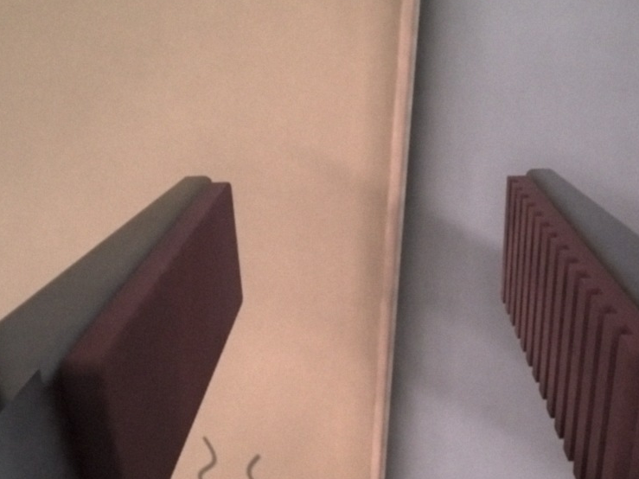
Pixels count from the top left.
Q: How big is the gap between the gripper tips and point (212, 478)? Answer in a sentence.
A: That's about 13.3 cm.
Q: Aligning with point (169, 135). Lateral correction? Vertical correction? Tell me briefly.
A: 5.1 cm left and 0.0 cm up, then it's aligned.
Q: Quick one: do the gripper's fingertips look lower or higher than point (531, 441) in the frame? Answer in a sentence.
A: The gripper's fingertips are higher in the frame.
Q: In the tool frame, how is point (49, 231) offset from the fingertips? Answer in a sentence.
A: Measured from the fingertips in the gripper's own frame, point (49, 231) lies 9.3 cm left, 3.0 cm down and 9.8 cm forward.
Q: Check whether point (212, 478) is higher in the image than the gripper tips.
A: No.
